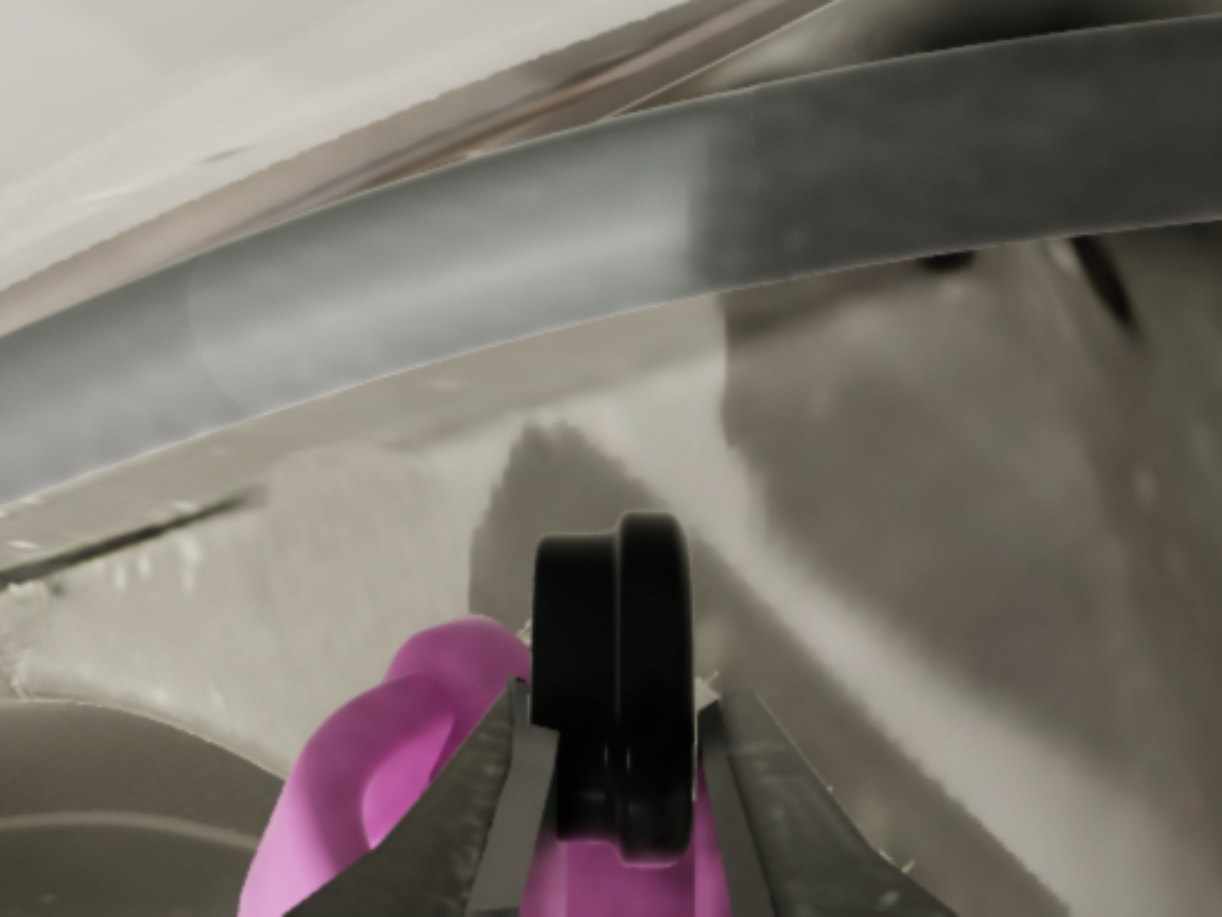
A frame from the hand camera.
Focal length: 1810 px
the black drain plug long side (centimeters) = 2.3
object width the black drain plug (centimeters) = 1.2
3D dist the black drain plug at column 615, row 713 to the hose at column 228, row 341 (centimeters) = 4.2
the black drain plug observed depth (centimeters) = 12.6
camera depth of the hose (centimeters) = 14.0
